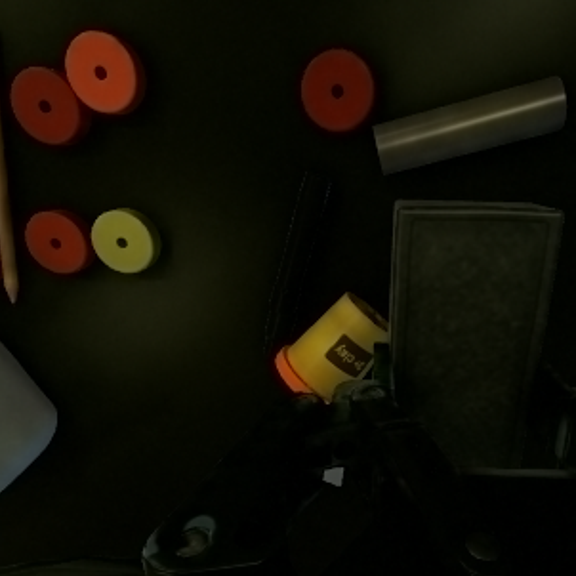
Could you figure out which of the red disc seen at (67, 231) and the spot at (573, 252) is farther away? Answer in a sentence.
Between the red disc seen at (67, 231) and the spot at (573, 252), the greater distance from the camera belongs to the red disc seen at (67, 231).
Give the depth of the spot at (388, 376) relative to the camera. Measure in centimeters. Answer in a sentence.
Seen from the camera, the spot at (388, 376) lies at a depth of 13.0 centimetres.
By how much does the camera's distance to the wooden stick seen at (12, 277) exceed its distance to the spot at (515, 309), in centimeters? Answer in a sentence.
The camera's distance to the wooden stick seen at (12, 277) is greater than its distance to the spot at (515, 309) by 17.4 centimetres.
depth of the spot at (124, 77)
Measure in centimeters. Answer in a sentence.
The estimated depth of the spot at (124, 77) from the camera is 24.1 centimetres.
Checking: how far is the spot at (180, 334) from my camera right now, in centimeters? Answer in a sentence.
Measured from the camera, the spot at (180, 334) is 29.4 centimetres away.
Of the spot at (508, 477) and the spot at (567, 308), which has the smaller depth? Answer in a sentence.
Of the spot at (508, 477) and the spot at (567, 308), the one in front from the camera's view is the spot at (508, 477).
